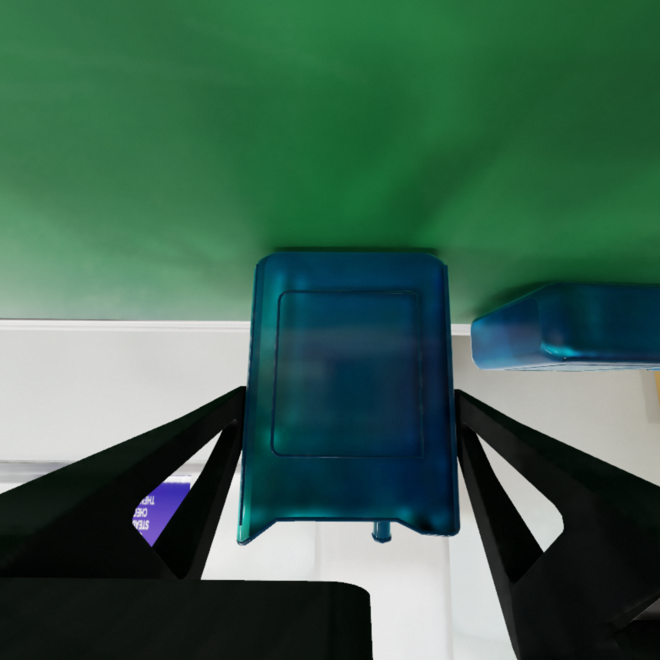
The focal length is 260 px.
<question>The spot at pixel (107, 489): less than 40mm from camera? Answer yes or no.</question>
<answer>No</answer>
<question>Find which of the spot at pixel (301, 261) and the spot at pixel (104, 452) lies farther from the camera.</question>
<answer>The spot at pixel (301, 261)</answer>
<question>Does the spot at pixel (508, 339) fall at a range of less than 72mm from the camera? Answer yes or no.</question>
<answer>No</answer>
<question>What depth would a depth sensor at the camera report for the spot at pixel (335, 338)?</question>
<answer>109mm</answer>
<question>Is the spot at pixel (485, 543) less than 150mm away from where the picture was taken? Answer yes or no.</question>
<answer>Yes</answer>
